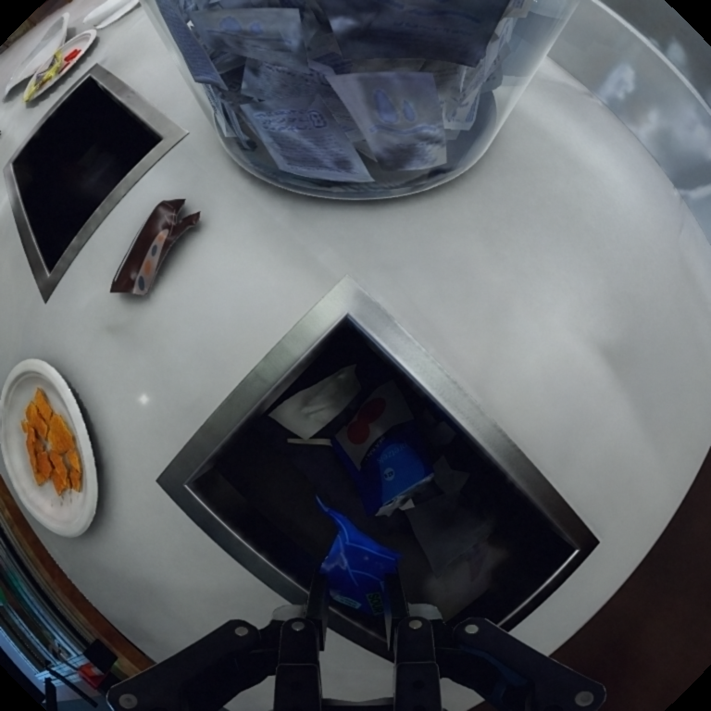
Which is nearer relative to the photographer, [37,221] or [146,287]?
[146,287]

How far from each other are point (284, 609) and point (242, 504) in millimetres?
135

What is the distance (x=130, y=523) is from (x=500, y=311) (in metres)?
0.303

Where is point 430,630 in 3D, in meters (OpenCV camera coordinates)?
(0.024, 0.090, 0.078)

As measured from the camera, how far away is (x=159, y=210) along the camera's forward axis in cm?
17.5

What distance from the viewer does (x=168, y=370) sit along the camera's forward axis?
0.607ft

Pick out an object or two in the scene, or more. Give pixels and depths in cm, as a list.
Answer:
- blue crumpled wrapper (366, 567): 11.9 cm
- dark brown candy wrapper (159, 239): 17.4 cm
- plate (55, 512): 17.0 cm

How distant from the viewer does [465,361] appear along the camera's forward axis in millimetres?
187

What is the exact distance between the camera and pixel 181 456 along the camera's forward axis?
18.2 cm

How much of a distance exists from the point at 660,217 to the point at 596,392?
204 millimetres

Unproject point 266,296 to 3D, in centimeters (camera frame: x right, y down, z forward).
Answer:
(-5.4, -3.5, 18.7)

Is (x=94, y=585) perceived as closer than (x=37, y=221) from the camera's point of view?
Yes

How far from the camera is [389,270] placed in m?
0.189

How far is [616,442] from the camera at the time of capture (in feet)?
0.613

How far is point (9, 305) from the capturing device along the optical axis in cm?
18.5

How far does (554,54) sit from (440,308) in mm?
339

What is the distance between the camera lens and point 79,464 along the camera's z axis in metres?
0.174
